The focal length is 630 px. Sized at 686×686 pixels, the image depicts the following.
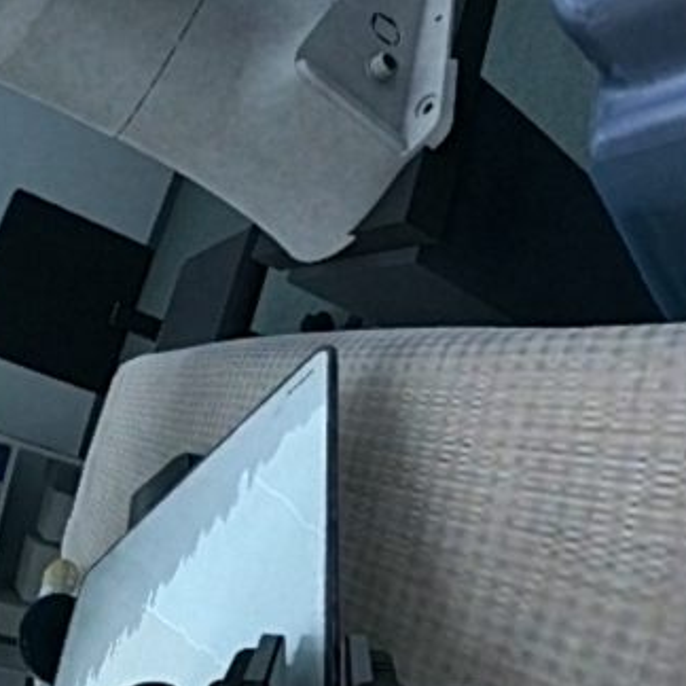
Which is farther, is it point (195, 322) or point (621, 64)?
point (195, 322)

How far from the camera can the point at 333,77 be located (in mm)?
305

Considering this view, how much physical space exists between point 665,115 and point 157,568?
1.189 feet

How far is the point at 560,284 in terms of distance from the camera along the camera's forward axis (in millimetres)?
413

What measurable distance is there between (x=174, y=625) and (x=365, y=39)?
322 mm

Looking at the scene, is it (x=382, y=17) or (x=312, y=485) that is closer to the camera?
(x=312, y=485)

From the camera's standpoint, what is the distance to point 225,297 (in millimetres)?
1337

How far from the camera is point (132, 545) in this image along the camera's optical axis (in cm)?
37.2

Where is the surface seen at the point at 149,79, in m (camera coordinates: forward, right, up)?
(0.278, -0.095, 0.129)

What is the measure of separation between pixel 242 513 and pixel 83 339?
4.709ft

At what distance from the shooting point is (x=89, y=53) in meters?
0.262

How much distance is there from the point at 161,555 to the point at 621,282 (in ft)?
1.272

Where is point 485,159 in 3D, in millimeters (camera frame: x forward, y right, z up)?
(370, 89, 113)

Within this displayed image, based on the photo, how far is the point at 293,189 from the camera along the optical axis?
1.096 feet

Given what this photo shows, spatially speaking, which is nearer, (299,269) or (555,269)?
(555,269)

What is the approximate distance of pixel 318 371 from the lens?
28.8cm

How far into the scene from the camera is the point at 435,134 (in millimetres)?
317
